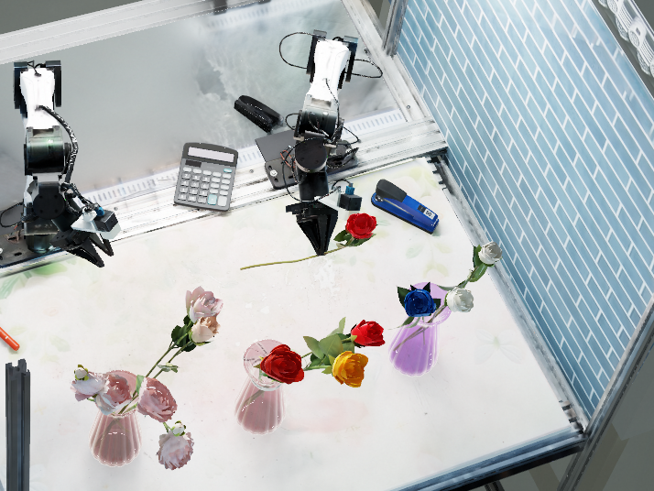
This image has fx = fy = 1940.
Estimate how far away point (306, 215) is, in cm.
363.8
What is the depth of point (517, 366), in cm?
401.0
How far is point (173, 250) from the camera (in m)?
4.07
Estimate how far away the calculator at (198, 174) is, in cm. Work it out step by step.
Actual size ≈ 12.1 cm
Endpoints: (178, 171), (234, 181)
Apparent size = √((234 − 178)² + (181 − 171)²) = 57 px
Depth = focal length × actual size / apparent size = 1940 × 12.1 / 57 = 411.8 cm
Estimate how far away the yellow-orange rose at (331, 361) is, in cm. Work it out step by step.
Actual size ≈ 6.9 cm
Endpoints: (327, 374), (340, 338)
Apparent size = √((340 − 327)² + (374 − 338)²) = 38 px
Depth = focal length × actual size / apparent size = 1940 × 6.9 / 38 = 352.3 cm
